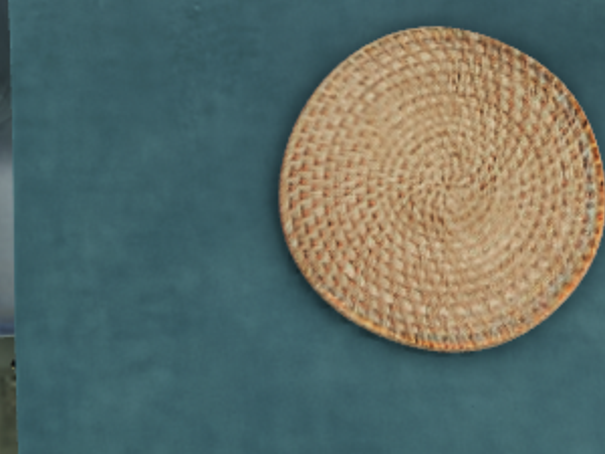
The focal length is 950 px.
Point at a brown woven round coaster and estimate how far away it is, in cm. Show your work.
Location: (499, 227)
Edges: (298, 118), (590, 264)
Apparent span = √((590 − 298)² + (264 − 118)²) = 326 px
Actual span ≈ 15.5 cm
Depth = focal length × actual span / apparent span = 950 × 15.5 / 326 = 45.2 cm
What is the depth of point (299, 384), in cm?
45.2
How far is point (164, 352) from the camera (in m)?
0.454
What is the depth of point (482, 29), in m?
0.476
